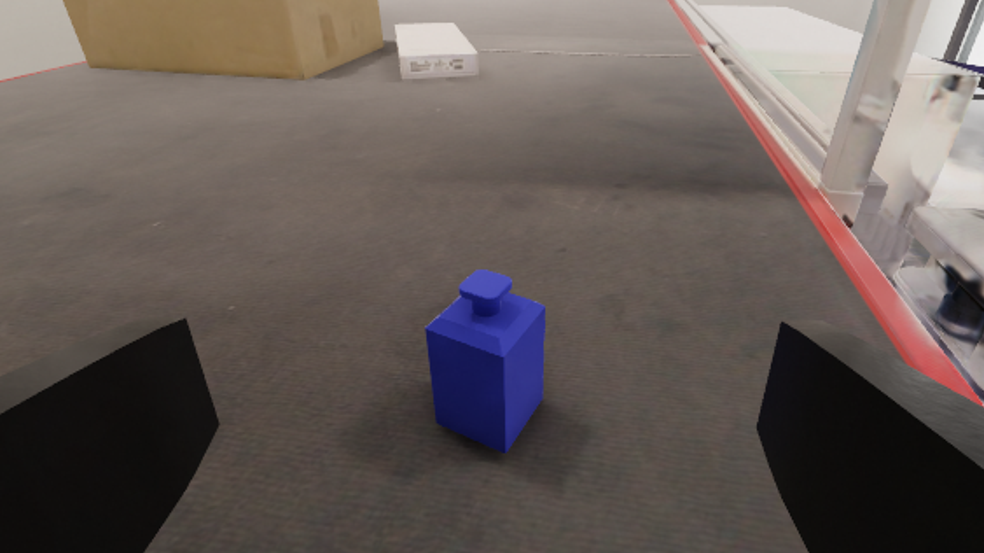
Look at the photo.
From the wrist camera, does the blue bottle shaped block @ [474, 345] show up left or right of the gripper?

left

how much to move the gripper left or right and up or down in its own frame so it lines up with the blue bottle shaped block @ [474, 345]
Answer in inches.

left: 1 in, then down: 3 in

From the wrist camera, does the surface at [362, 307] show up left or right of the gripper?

left

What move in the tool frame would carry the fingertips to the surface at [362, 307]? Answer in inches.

left: 5 in, then down: 5 in, then forward: 11 in

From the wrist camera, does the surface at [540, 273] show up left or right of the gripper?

right

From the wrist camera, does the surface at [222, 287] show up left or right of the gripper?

left

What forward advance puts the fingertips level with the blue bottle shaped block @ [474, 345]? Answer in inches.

6 in

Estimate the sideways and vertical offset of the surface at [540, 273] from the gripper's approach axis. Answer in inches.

right: 1 in, then down: 5 in

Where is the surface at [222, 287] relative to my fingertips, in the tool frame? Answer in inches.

left: 9 in, then down: 5 in, then forward: 12 in

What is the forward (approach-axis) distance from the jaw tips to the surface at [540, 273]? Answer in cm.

33 cm

